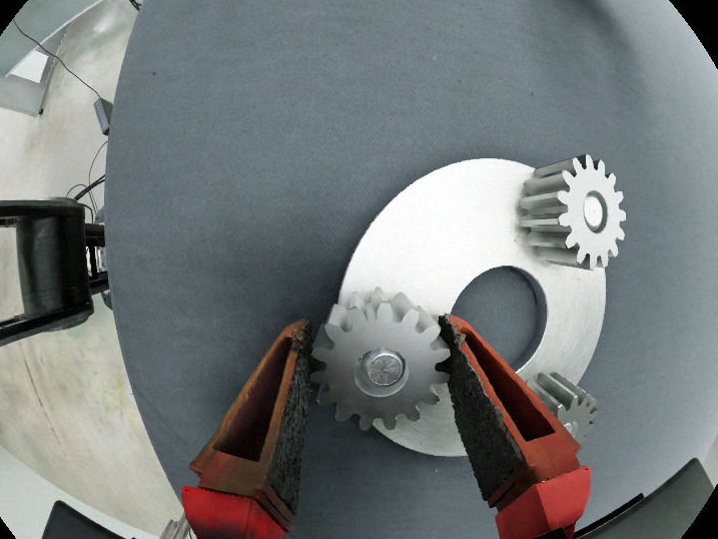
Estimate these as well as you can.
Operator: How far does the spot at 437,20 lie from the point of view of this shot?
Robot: 101 millimetres
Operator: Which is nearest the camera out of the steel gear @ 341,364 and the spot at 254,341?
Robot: the steel gear @ 341,364
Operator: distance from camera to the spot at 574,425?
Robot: 93 millimetres
